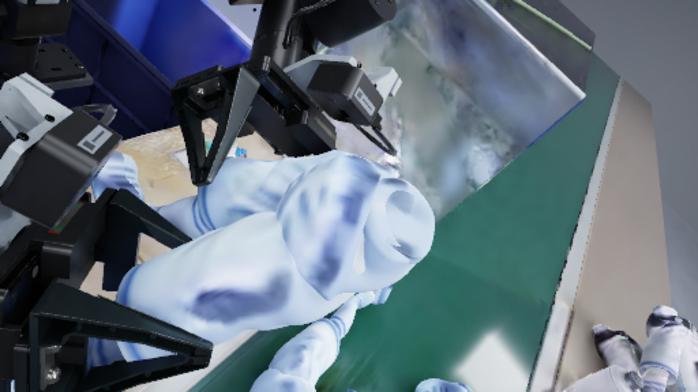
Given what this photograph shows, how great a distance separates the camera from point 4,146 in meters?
0.741

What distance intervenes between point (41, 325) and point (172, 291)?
57mm

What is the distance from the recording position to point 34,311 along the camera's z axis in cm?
19.1

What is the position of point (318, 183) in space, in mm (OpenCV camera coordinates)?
(-17, -7, 253)

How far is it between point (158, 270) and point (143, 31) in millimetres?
1380

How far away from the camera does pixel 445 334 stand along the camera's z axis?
84.7 centimetres

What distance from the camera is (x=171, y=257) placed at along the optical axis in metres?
0.254

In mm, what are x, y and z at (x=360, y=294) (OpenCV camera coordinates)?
(18, 156, 737)

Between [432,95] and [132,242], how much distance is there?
641 millimetres

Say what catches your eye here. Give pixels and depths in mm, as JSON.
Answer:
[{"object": "figure legs", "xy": [246, 219], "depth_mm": 256}]

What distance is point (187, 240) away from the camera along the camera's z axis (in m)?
0.292

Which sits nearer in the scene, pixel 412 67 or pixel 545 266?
pixel 412 67

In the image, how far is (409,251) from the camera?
240 millimetres

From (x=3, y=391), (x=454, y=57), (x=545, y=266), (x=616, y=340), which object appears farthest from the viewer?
(x=545, y=266)

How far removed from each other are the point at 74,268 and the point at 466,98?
689 millimetres

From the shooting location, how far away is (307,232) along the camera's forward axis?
0.763 ft

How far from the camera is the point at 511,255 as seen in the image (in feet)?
3.827

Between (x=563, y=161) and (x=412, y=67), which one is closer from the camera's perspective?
(x=412, y=67)
